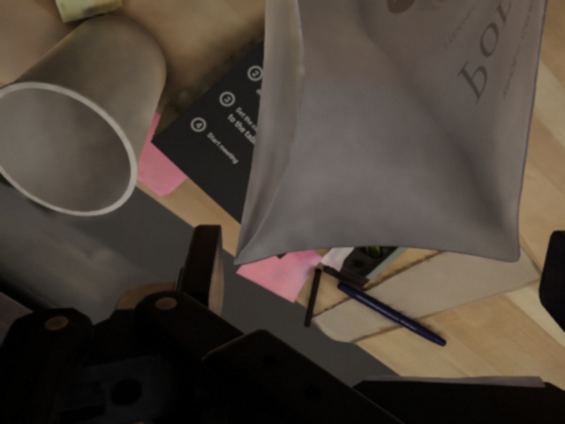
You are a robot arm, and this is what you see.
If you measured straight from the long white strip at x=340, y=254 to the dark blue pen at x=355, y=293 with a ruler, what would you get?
about 2.8 inches
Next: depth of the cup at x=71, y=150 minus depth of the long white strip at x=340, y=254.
about -4.0 inches
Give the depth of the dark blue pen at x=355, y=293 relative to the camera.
about 23.6 inches
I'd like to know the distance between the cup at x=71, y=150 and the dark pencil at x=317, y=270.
about 10.4 inches
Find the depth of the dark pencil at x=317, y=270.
about 23.4 inches
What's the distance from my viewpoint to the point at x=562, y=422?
about 3.5 inches
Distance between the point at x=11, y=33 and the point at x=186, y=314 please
about 17.1 inches
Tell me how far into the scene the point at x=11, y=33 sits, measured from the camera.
about 18.3 inches
